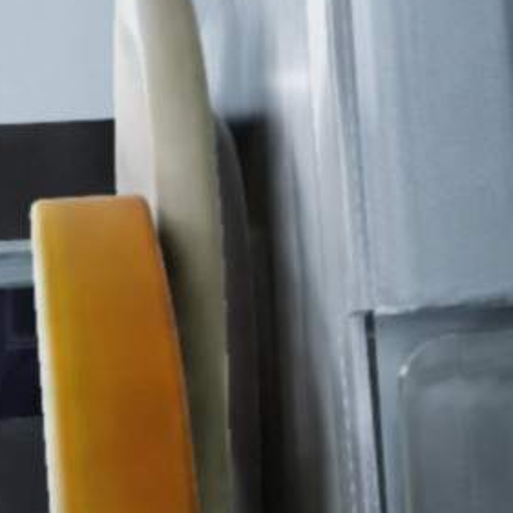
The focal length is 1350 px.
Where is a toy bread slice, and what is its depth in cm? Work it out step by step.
Pixel: (121, 389)
Edge pixels: (47, 458), (191, 448)
Size in pixels = sqrt((191 - 47)**2 + (458 - 448)**2) = 144 px
Actual size ~ 2.0 cm
Distance from the camera = focal length * actual size / size in pixels = 1350 * 2.0 / 144 = 18.8 cm
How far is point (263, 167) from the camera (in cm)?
26.2
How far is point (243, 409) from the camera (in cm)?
25.8
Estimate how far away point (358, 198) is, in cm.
18.7
